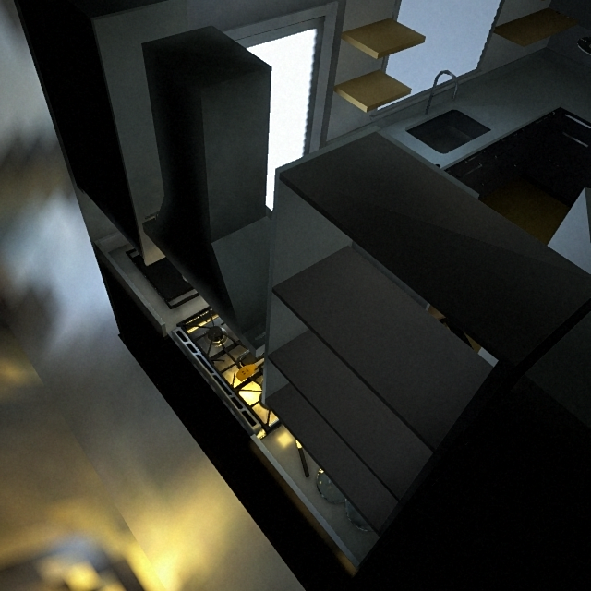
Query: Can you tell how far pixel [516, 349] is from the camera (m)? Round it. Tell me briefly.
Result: Approximately 0.8 metres.
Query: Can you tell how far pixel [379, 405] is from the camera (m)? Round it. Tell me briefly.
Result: Approximately 1.6 metres.
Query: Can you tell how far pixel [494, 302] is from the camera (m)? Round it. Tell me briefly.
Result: Approximately 0.9 metres.
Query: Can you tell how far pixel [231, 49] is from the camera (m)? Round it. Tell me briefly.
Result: Approximately 1.3 metres.
